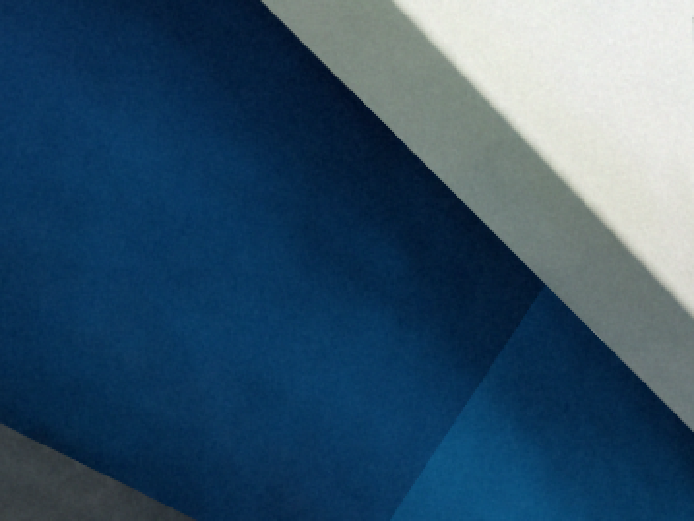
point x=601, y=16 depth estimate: 0.17 metres
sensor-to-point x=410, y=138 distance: 0.19 metres
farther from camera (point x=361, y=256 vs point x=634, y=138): point x=361, y=256
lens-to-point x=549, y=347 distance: 1.01 metres
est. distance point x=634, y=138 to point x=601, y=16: 0.03 metres
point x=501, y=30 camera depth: 0.16 metres
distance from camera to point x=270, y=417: 0.87 metres
